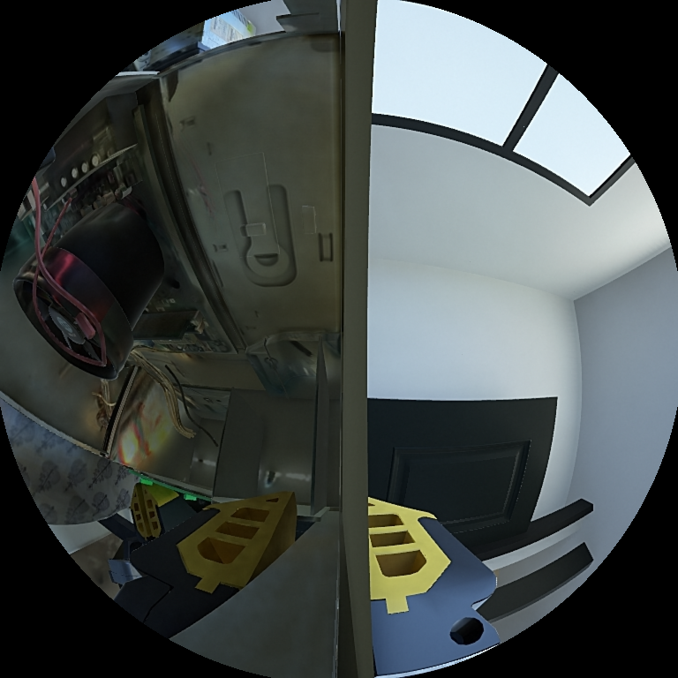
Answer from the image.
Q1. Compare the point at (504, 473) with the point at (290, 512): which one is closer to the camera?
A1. point at (290, 512)

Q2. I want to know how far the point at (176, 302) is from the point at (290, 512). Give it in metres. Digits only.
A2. 0.179

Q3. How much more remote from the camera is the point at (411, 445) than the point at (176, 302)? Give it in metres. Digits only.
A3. 0.559

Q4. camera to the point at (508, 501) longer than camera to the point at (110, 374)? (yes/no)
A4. yes

